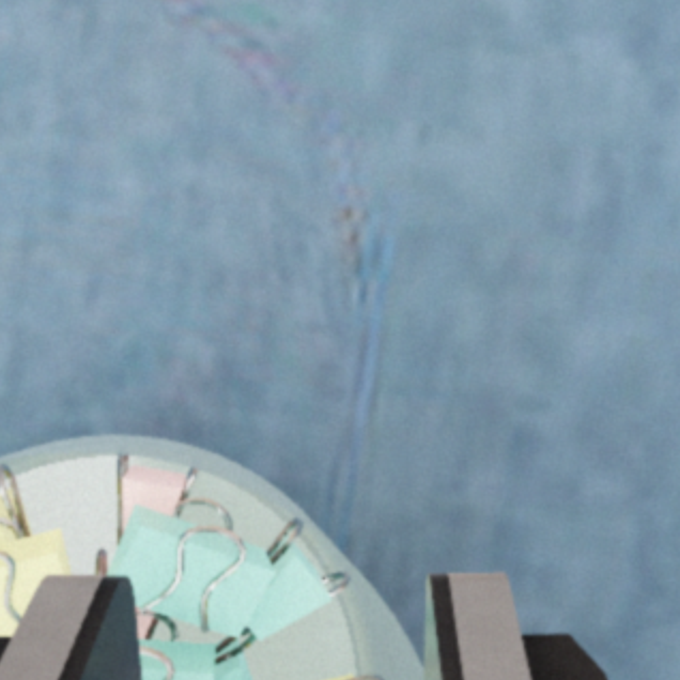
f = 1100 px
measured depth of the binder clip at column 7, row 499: 17 cm
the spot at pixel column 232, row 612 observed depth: 16 cm
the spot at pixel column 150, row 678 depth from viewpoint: 16 cm
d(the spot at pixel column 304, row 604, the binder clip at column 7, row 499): 5 cm
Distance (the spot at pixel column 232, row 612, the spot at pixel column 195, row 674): 1 cm
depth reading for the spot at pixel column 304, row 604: 17 cm
